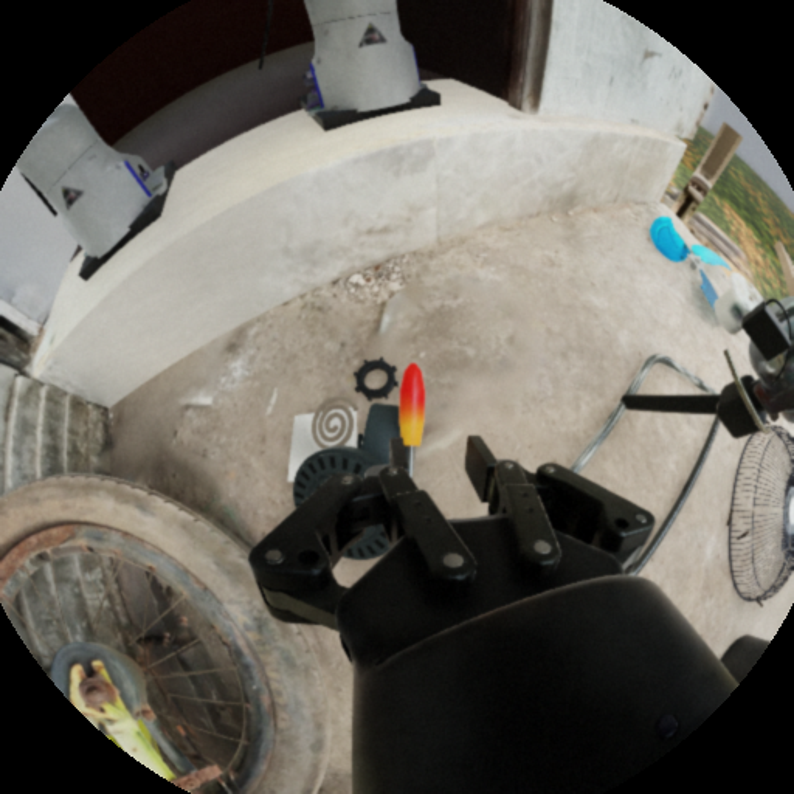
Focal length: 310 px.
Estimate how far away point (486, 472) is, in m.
0.135
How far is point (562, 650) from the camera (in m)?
0.026
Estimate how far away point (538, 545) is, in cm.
7.0
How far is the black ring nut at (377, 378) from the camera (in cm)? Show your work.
Actual size ≈ 4.5 cm
Endpoints: (356, 381), (395, 377)
Apparent size = √((395 − 356)² + (381 − 377)²) = 39 px
Distance = focal length × actual size / apparent size = 310 × 4.5 / 39 = 35.8 cm
